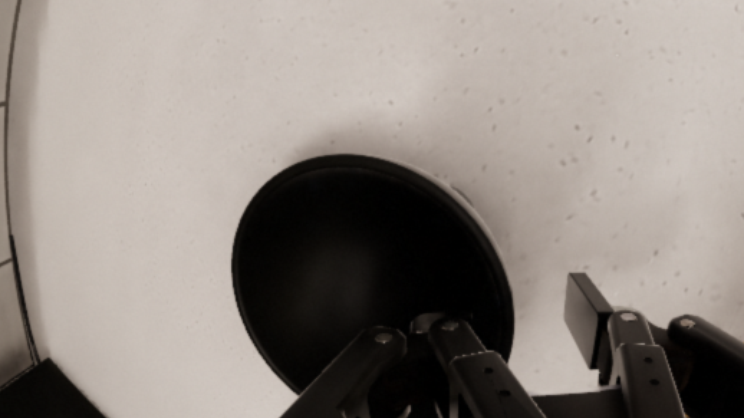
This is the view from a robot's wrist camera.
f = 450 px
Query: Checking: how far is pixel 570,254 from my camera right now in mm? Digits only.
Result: 199
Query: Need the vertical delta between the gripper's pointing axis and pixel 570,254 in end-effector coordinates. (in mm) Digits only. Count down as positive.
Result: -5
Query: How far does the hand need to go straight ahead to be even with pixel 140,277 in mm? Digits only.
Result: 117
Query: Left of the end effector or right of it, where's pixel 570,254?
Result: right
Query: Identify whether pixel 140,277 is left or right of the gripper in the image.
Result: left
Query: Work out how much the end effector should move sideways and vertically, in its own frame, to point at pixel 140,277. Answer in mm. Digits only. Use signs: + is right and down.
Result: (-262, 45)
